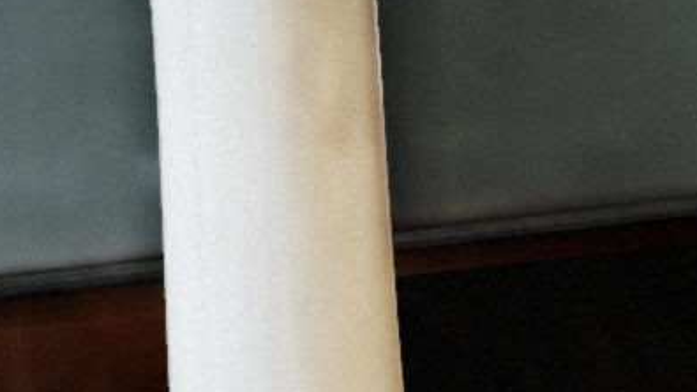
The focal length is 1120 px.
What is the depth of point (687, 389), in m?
0.382
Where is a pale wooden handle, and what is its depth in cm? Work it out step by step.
Location: (240, 218)
Edge pixels: (168, 351), (398, 337)
Apparent size = √((398 − 168)² + (351 − 337)²) = 230 px
Real size ≈ 3.1 cm
Depth = focal length × real size / apparent size = 1120 × 3.1 / 230 = 15.1 cm
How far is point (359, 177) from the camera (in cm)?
14.9
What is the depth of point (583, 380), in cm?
38.5
